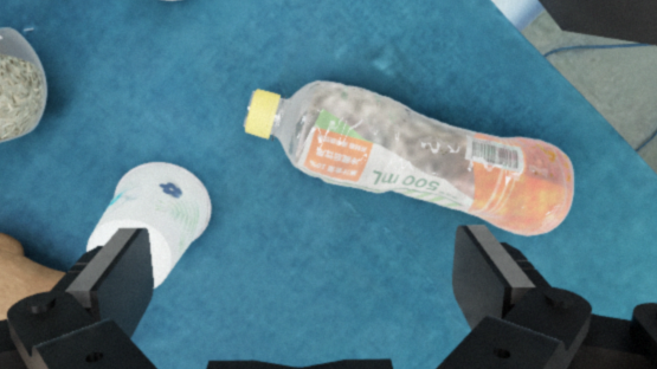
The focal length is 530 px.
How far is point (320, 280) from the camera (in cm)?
43.2
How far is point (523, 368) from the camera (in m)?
0.077
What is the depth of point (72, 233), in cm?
41.7
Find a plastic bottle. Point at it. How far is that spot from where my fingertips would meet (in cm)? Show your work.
Where the fingertips would meet: pixel (303, 248), depth ≈ 15.6 cm
Plastic bottle: pixel (313, 136), depth ≈ 32.5 cm
Ahead = object depth - fingertip depth = 32.5 - 15.6 = 16.9 cm
Right of the fingertips ≈ 0.3 cm
Down from the fingertips ≈ -4.3 cm
Straight-line distance = √(ahead² + right² + down²) = √(16.9² + 0.3² + (-4.3)²) = 17.4 cm
